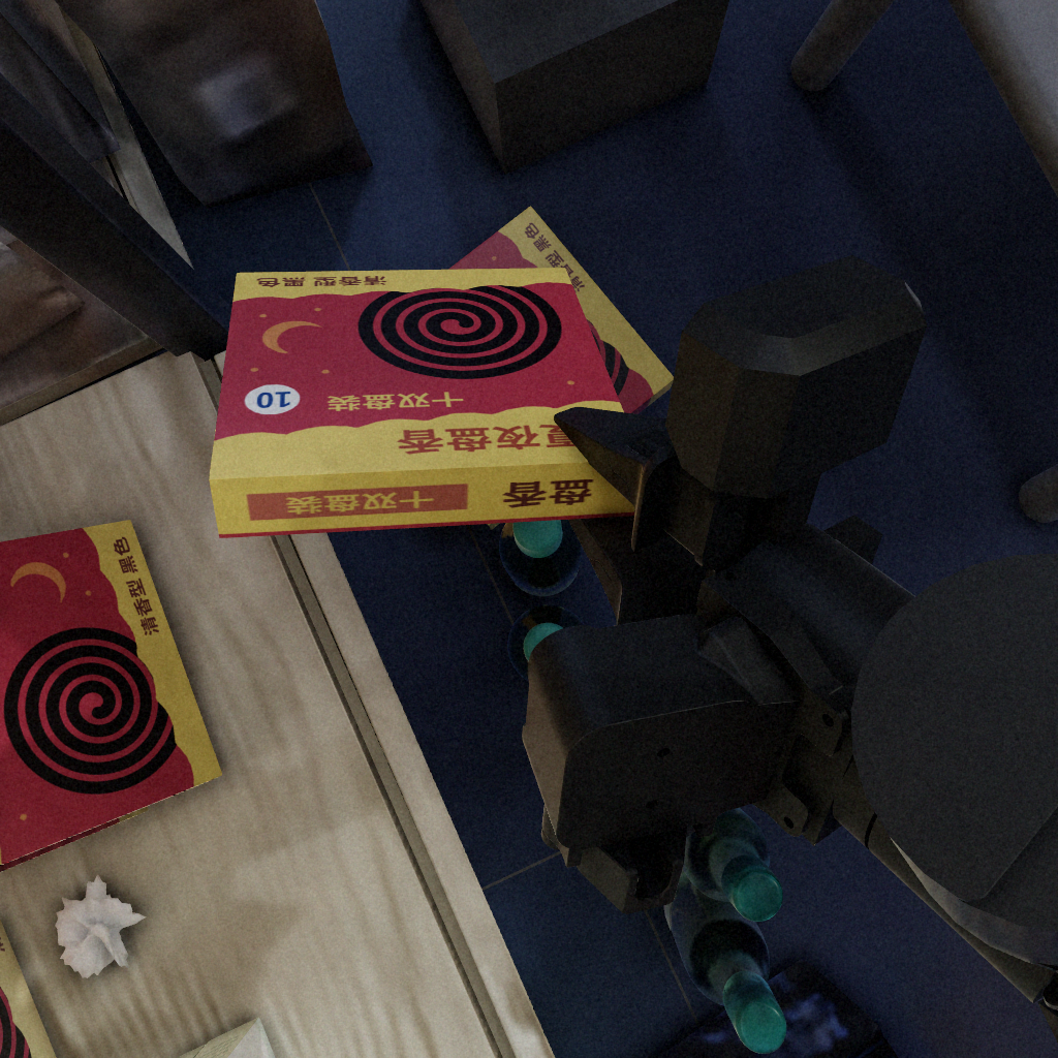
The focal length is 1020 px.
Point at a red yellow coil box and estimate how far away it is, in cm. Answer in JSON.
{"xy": [349, 426], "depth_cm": 32.1}
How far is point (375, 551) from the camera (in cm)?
61.3
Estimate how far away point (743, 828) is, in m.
0.480
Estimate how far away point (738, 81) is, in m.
0.640
